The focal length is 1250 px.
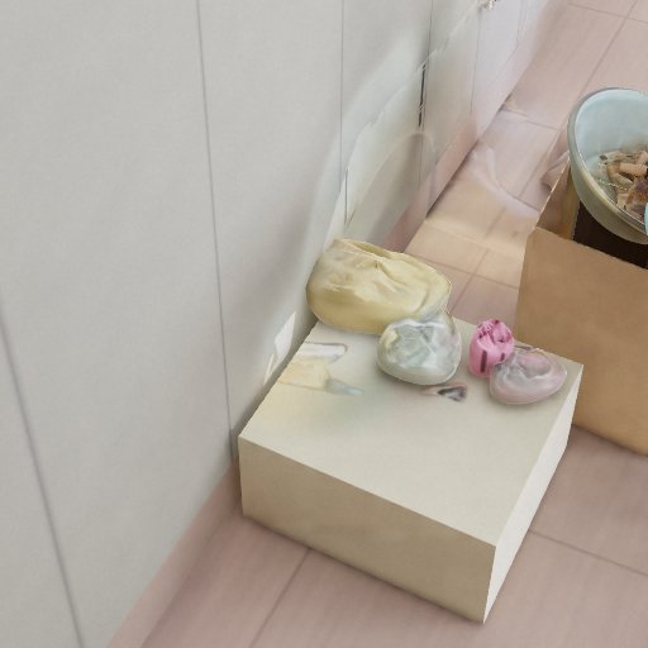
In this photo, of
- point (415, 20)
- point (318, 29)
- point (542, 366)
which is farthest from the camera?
point (415, 20)

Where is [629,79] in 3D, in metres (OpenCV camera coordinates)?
(0.802, -0.643, 3.293)

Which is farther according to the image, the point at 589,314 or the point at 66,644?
the point at 589,314

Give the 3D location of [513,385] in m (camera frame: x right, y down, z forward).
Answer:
(0.321, 0.104, 2.130)

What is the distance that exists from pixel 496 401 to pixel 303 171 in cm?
51.9

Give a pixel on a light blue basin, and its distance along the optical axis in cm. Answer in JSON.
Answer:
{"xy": [592, 137], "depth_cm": 233.2}

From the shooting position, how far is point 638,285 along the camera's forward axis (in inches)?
83.84

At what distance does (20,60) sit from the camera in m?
1.254

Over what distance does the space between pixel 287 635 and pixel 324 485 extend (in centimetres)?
26.0

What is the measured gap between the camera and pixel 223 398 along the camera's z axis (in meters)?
2.047

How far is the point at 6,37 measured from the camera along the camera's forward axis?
122.2 centimetres

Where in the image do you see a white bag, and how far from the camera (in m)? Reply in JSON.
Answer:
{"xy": [422, 342], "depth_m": 2.164}

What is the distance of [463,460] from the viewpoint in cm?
207.1

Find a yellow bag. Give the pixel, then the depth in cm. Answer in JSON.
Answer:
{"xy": [382, 286], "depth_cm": 220.2}

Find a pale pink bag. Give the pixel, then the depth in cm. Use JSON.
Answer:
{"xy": [541, 371], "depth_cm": 215.5}

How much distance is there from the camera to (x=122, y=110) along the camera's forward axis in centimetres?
146.6

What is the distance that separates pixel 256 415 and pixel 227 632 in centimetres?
36.3

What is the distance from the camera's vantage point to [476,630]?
6.879ft

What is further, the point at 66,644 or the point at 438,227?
the point at 438,227

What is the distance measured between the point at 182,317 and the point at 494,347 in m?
0.612

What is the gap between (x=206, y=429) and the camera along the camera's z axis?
79.67 inches
